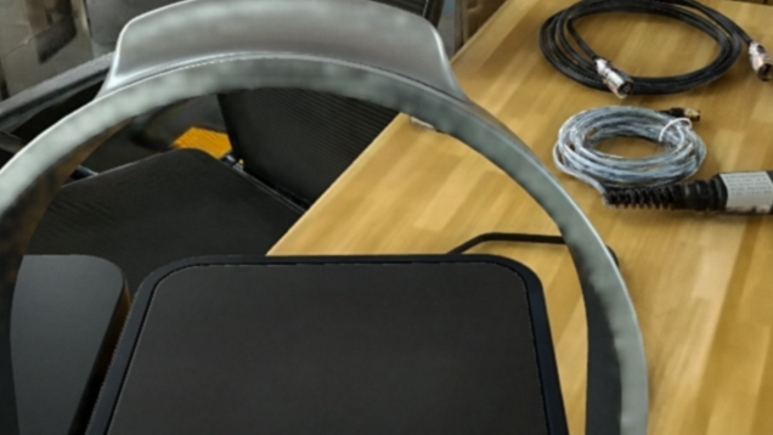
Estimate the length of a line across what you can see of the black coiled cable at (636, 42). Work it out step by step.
Actual size ≈ 24.6 cm
Edges: (540, 50), (747, 34)
Apparent size = √((747 − 540)² + (50 − 34)²) = 208 px
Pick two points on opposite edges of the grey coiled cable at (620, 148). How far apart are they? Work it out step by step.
Actual size ≈ 13.9 cm
Edges: (559, 148), (705, 148)
Apparent size = 705 − 559 = 146 px
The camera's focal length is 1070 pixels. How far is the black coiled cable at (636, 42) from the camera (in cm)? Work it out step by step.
Depth = focal length × actual size ÷ apparent size = 1070 × 24.6 ÷ 208 = 126.5 cm
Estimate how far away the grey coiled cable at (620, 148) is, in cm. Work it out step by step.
Depth = focal length × actual size ÷ apparent size = 1070 × 13.9 ÷ 146 = 101.9 cm
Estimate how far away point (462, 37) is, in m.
1.59
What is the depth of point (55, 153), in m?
0.16
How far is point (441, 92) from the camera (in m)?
0.17
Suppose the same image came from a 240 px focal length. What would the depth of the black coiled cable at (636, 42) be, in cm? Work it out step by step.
Depth = focal length × actual size ÷ apparent size = 240 × 24.6 ÷ 208 = 28.4 cm
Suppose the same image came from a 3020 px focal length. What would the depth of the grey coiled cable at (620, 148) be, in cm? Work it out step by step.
Depth = focal length × actual size ÷ apparent size = 3020 × 13.9 ÷ 146 = 287.5 cm
